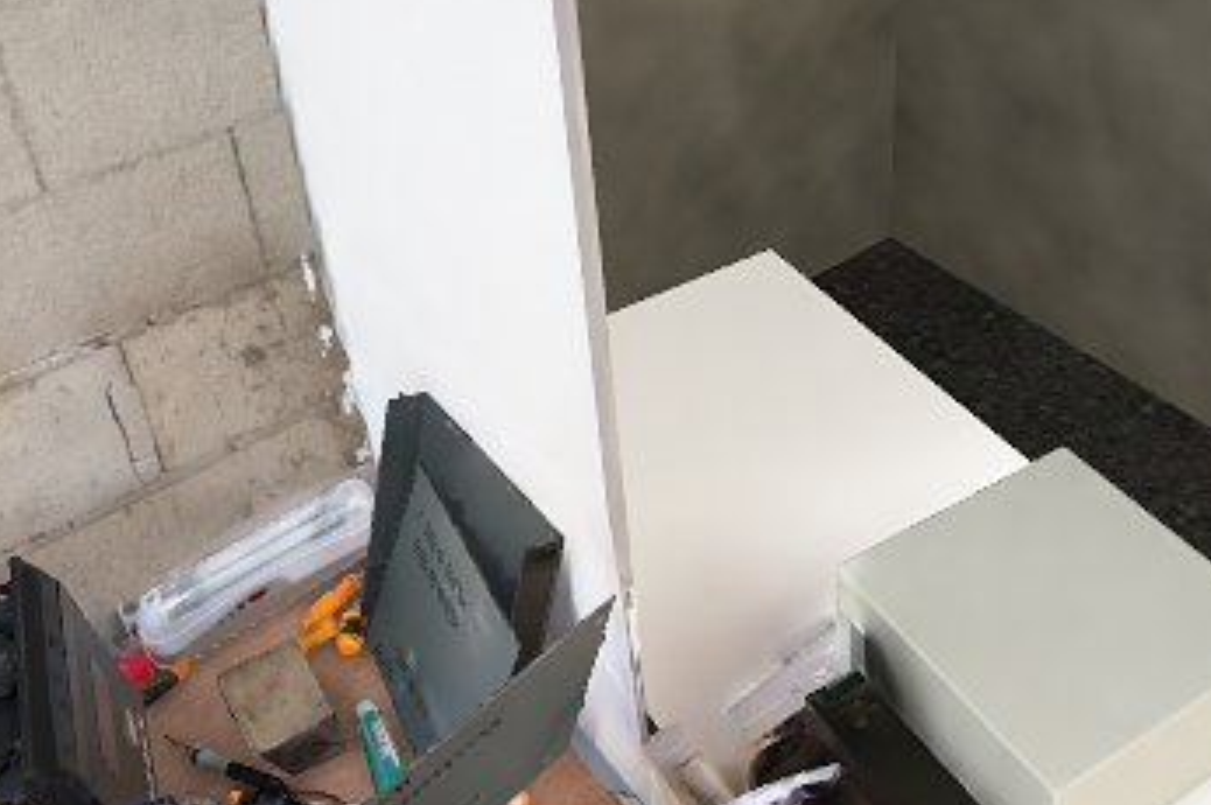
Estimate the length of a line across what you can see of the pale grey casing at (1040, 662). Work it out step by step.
True size ≈ 33.0 cm
Endpoints: (943, 762), (1169, 532)
Apparent size = √((1169 - 943)² + (762 - 532)²) = 322 px
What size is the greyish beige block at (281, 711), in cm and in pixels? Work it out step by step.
True size ≈ 13.3 cm
Endpoints: (255, 658), (311, 769)
Apparent size = √((311 - 255)² + (769 - 658)²) = 124 px
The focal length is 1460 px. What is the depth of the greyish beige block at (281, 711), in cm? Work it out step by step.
Depth = focal length × true size / apparent size = 1460 × 13.3 / 124 = 156.6 cm
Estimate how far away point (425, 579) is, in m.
1.555
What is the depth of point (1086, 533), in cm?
149.5
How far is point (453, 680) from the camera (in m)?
1.480
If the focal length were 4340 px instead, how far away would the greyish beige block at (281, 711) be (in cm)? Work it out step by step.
Depth = focal length × true size / apparent size = 4340 × 13.3 / 124 = 465.5 cm
